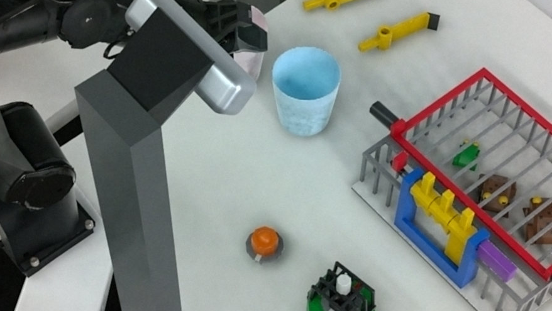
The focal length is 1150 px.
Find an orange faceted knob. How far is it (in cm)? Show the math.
Position in the image: (261, 242)
Opposite edges: (253, 231), (275, 259)
Size in the image = √((275 − 253)² + (259 − 231)²) = 36 px
Physical size ≈ 3.8 cm
Distance = focal length × physical size / size in the image = 1150 × 3.8 / 36 = 121.4 cm
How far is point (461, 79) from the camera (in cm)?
135.0
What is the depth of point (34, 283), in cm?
121.5
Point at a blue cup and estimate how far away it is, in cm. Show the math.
Position in the image: (312, 77)
Opposite edges: (290, 132), (313, 47)
Size in the image = √((313 − 290)² + (132 − 47)²) = 88 px
Physical size ≈ 10.0 cm
Distance = focal length × physical size / size in the image = 1150 × 10.0 / 88 = 130.7 cm
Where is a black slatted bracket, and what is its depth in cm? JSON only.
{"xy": [320, 289], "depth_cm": 115.5}
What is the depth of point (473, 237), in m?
1.12
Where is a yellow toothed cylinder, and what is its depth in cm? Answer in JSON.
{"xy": [425, 201], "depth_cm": 115.5}
